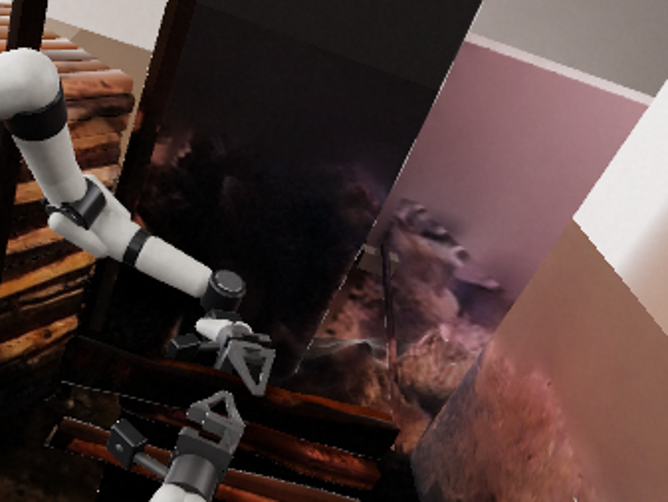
Compute the depth of pixel (x=639, y=423) in camera coordinates. Around 0.85 m
Report the depth value at the long plank near (x=254, y=491). Around 1.08 m
So how far away from us is pixel (x=486, y=477) in this picture? Around 1.08 m
From the camera's point of view, is pixel (x=153, y=415) or pixel (x=341, y=135) farther away? Pixel (x=341, y=135)
Let me check the distance from pixel (x=486, y=477) to the long plank near (x=254, y=491). Around 0.34 m
